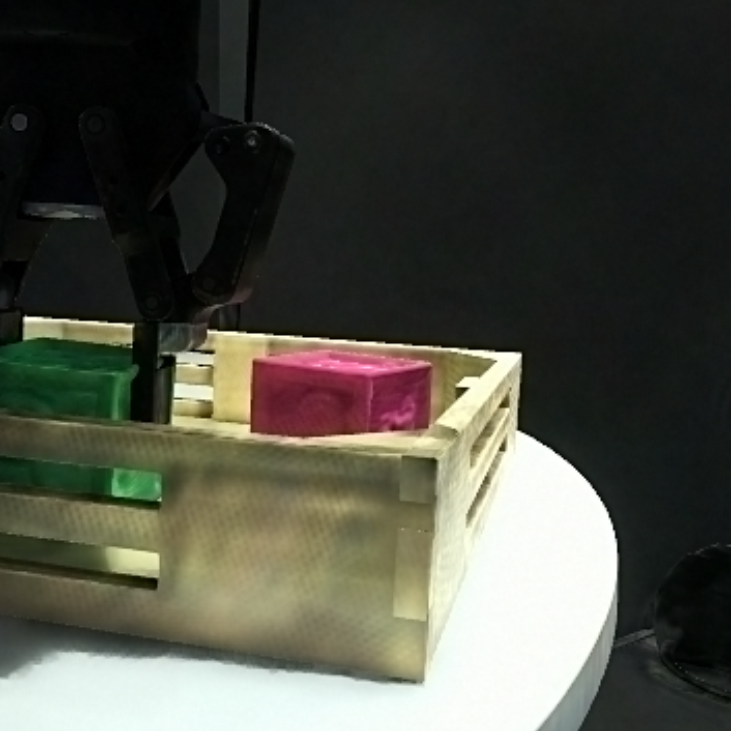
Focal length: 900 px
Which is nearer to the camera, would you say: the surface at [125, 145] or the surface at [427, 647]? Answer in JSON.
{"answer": "surface at [427, 647]"}
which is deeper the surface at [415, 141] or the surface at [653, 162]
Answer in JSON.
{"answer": "surface at [653, 162]"}
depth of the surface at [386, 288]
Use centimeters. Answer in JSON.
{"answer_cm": 149}
